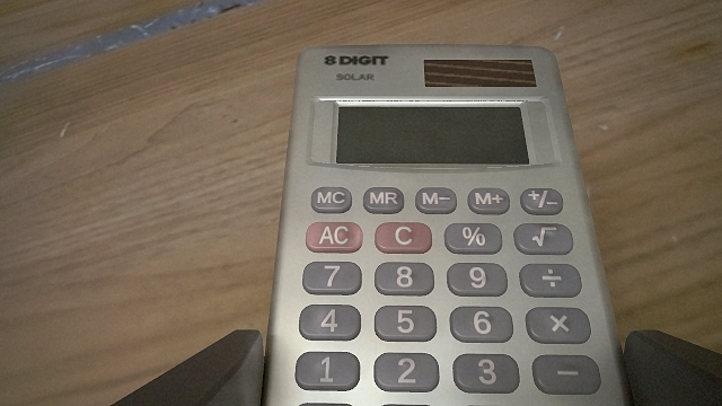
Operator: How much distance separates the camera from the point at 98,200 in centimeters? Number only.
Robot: 22.1
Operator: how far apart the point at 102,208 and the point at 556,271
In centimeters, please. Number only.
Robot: 18.6
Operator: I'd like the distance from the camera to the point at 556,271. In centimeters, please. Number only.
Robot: 9.1
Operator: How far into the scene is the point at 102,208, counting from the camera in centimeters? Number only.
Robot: 21.7
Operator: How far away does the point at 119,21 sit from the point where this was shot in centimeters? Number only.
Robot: 30.5
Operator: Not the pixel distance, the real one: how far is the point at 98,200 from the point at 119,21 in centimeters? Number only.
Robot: 13.5
